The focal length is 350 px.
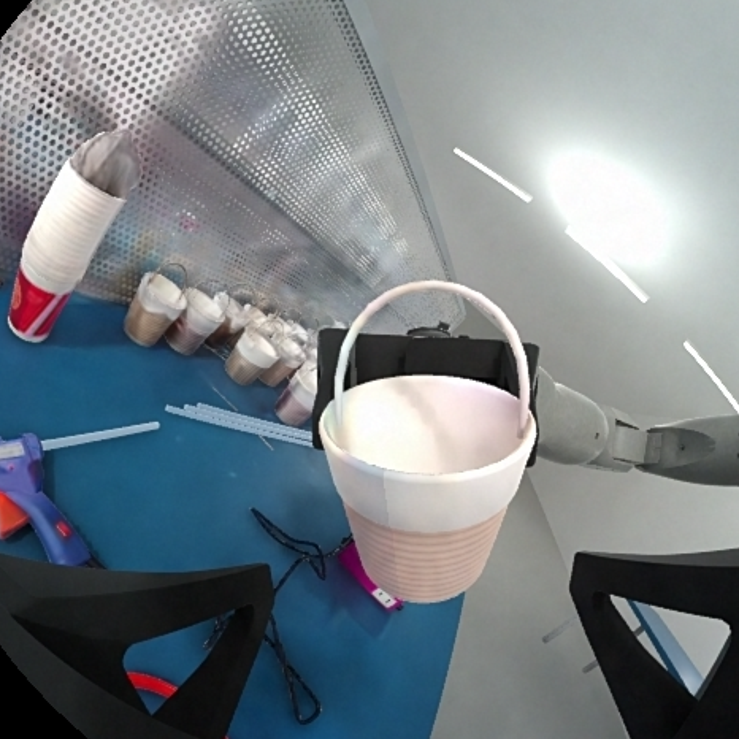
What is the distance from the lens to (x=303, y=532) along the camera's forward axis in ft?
1.289

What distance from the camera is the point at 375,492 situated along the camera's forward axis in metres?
0.094

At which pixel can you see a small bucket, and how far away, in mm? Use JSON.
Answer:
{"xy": [162, 308], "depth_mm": 382}

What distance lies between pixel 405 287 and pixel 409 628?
16.85 inches

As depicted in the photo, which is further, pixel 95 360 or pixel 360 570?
pixel 360 570

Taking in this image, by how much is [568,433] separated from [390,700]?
36.0 cm

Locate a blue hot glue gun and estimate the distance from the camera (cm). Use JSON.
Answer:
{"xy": [30, 454], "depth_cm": 16.9}

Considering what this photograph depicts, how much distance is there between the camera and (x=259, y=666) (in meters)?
0.203

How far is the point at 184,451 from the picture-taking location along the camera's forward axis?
34.7cm

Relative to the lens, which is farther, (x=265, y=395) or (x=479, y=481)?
(x=265, y=395)

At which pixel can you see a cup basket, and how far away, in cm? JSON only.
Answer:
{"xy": [381, 446], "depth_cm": 15.6}

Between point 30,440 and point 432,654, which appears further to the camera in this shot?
point 432,654

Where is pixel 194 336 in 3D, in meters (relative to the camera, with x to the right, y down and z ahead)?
(-0.252, -0.042, 0.465)

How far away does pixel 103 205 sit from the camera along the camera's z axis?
0.218 metres

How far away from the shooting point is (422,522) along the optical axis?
9.4 cm

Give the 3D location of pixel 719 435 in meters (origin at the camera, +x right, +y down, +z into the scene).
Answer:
(0.487, 0.109, 0.317)

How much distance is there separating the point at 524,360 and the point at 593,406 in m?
0.399

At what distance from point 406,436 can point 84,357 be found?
363mm

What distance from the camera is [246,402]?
0.530 metres

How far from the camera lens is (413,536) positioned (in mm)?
100
